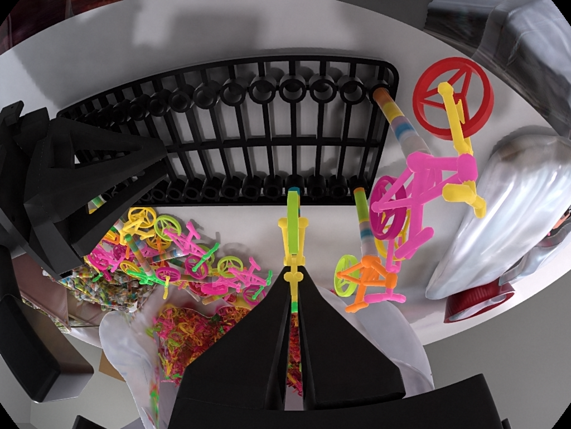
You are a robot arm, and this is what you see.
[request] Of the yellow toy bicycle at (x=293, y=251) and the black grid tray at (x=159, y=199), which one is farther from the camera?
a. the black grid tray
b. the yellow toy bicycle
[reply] a.
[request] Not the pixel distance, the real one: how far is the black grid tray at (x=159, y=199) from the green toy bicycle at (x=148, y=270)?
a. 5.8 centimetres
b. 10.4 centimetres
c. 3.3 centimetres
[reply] b.
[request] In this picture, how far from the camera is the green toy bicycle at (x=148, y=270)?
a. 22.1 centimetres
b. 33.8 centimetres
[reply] a.
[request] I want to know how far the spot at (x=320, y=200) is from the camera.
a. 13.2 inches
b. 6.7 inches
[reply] b.
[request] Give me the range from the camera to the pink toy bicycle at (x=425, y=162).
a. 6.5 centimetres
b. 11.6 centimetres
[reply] a.
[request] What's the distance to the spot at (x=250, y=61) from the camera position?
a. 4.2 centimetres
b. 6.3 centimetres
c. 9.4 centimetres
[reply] c.
